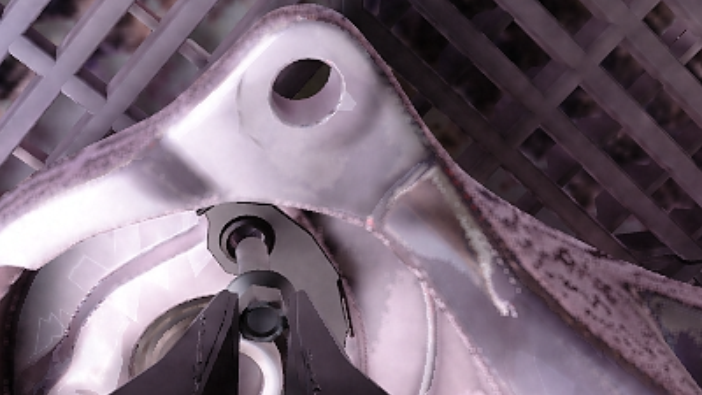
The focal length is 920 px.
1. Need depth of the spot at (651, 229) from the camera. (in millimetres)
235 mm
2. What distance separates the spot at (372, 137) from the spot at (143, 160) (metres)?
0.037 m
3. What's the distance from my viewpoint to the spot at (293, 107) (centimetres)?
15.5 cm
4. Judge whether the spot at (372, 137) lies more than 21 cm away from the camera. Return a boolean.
False
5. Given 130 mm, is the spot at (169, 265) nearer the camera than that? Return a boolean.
False
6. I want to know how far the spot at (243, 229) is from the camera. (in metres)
0.182 m
